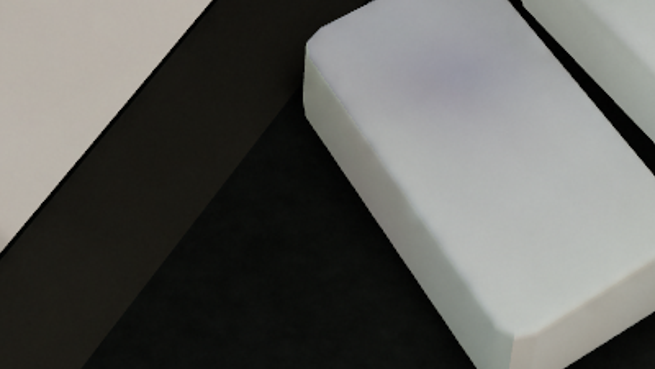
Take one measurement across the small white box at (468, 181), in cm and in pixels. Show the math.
Physical size ≈ 3.3 cm
Edge pixels: (388, 237), (590, 99)
Size in pixels = √((590 - 388)² + (237 - 99)²) = 245 px
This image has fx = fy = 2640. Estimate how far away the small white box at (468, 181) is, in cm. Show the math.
Distance = focal length × physical size / size in pixels = 2640 × 3.3 / 245 = 35.6 cm
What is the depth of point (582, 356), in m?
0.330
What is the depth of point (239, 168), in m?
0.355
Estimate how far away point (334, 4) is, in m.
0.380
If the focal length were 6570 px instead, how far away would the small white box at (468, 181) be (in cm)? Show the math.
Distance = focal length × physical size / size in pixels = 6570 × 3.3 / 245 = 88.5 cm
